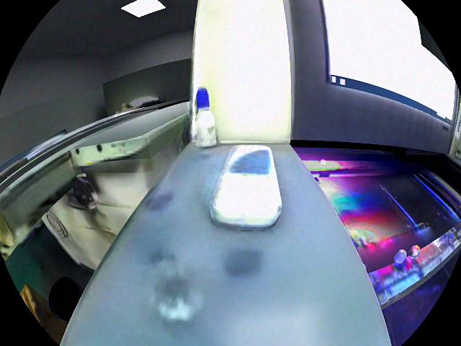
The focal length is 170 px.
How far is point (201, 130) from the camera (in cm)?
21.7
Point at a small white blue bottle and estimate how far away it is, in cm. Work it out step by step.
Pixel: (203, 125)
Endpoints: (203, 108), (207, 147)
Size in the image = √((207 - 203)² + (147 - 108)²) = 39 px
Physical size ≈ 5.3 cm
Distance = focal length · physical size / size in the image = 170 · 5.3 / 39 = 23.1 cm
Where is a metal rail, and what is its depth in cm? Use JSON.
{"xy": [382, 280], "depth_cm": 8.9}
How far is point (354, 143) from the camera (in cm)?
56.8
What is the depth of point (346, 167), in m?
0.308
